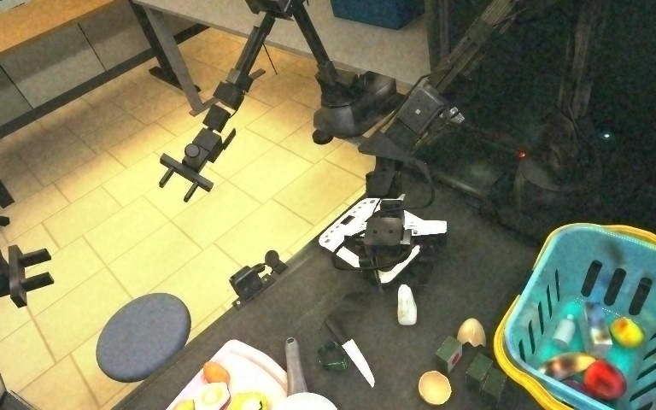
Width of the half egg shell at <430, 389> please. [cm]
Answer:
4.3
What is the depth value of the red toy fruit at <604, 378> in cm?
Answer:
56.5
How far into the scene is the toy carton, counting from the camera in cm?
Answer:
59.8
